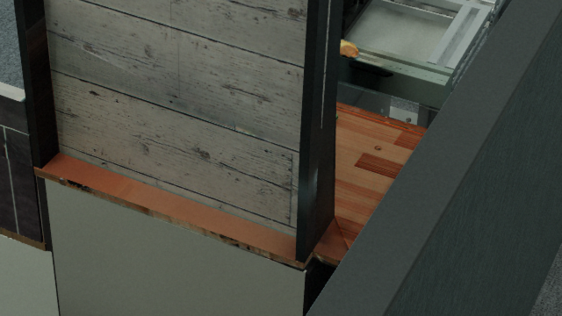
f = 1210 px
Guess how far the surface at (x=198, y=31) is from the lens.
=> Around 121 cm.
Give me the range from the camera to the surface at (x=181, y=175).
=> Around 134 cm.
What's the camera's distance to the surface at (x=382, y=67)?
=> Around 159 cm.
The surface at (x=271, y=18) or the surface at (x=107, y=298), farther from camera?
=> The surface at (x=107, y=298).
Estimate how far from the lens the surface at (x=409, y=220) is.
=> Around 103 cm.
